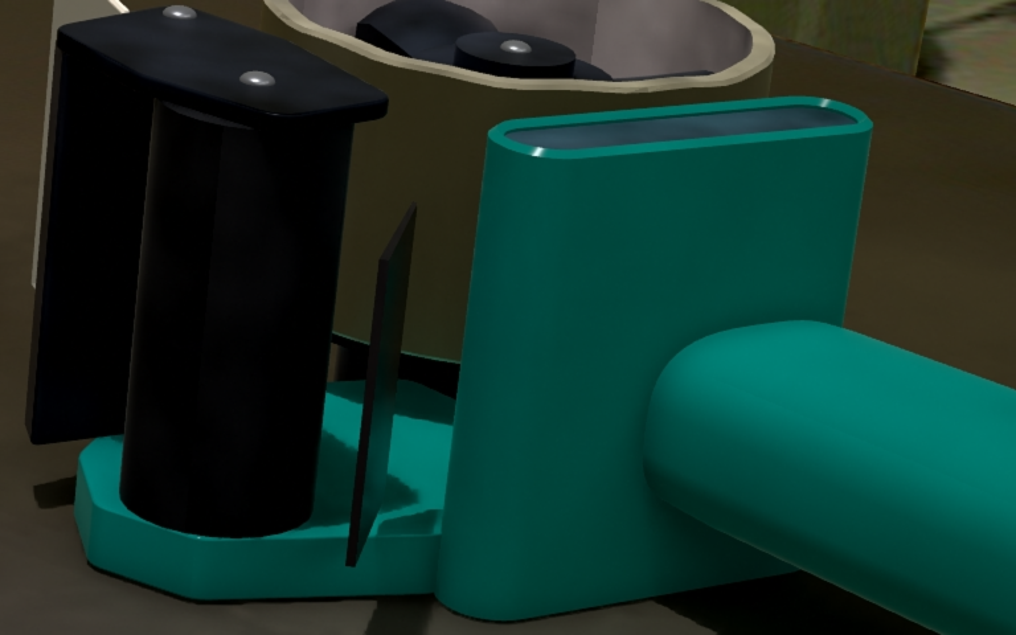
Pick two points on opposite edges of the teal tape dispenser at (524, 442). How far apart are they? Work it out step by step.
Physical size ≈ 7.4 cm
Endpoints: (512, 620), (547, 116)
Size in pixels = √((547 − 512)² + (620 − 116)²) = 505 px
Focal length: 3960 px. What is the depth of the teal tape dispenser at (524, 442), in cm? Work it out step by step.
Depth = focal length × physical size ÷ size in pixels = 3960 × 7.4 ÷ 505 = 58.0 cm
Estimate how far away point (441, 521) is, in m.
0.591
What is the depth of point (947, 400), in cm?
56.8
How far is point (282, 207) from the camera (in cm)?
56.0
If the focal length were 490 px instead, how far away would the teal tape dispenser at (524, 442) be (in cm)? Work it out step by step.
Depth = focal length × physical size ÷ size in pixels = 490 × 7.4 ÷ 505 = 7.2 cm
